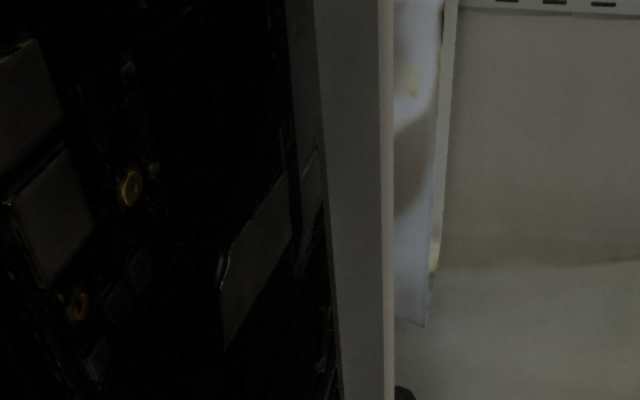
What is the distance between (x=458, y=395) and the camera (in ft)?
1.928

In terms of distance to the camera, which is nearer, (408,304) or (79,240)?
(79,240)

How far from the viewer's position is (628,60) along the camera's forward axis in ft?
1.200

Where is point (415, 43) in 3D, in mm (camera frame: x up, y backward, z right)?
(73, -296, 45)

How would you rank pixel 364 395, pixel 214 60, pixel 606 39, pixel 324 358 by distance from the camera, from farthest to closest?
pixel 606 39 > pixel 324 358 > pixel 214 60 > pixel 364 395

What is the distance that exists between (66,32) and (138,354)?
0.173ft

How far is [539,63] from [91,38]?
339 mm

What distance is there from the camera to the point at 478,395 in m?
0.580

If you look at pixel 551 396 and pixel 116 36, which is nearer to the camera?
pixel 116 36

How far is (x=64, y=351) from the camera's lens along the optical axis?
9.1 centimetres

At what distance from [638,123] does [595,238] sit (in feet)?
0.309

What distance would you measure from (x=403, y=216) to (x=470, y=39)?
0.121 metres

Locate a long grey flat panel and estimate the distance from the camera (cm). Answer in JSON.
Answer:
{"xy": [367, 306], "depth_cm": 4.5}

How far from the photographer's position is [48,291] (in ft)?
0.284

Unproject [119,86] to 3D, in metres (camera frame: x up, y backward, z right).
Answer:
(0.017, -0.098, -0.031)

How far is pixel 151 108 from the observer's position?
110 mm

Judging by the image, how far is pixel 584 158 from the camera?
1.345 feet

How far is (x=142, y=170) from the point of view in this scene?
0.353 ft
